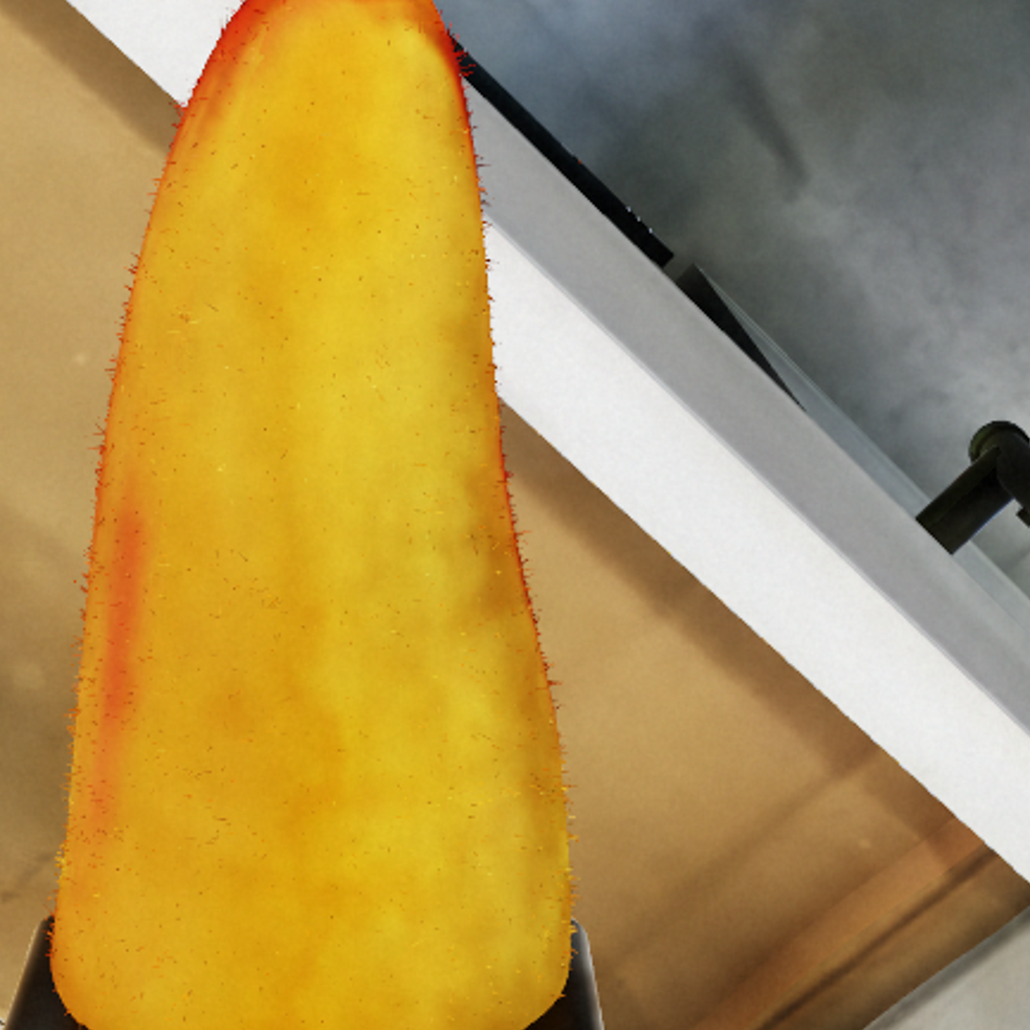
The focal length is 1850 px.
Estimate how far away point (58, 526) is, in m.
0.265
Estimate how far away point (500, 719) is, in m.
0.107
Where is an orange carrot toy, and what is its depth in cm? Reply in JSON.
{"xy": [296, 729], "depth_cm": 10.3}
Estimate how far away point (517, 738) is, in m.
0.109
